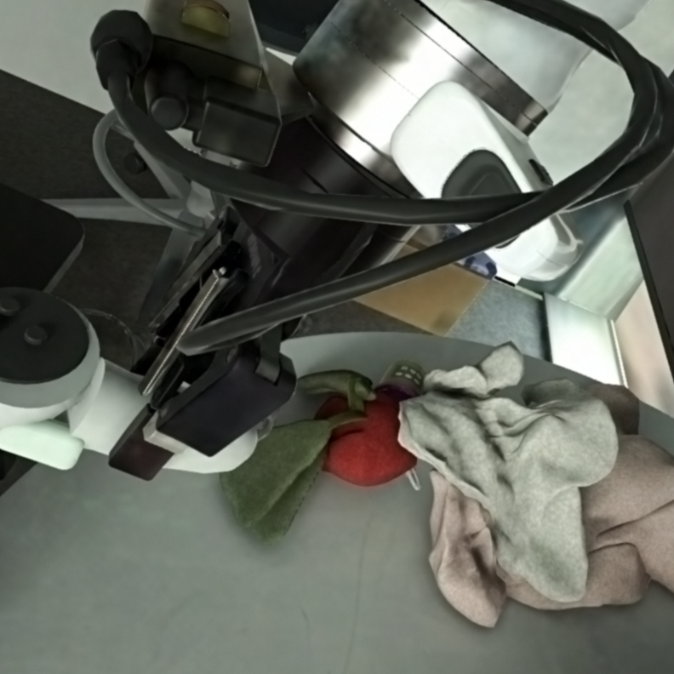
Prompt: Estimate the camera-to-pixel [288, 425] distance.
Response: Roughly 23.2 in.

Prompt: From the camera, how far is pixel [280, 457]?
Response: Roughly 22.8 in.

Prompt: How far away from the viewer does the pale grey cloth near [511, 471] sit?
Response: Roughly 24.3 in.

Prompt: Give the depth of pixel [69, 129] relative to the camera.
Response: Roughly 80.8 in.

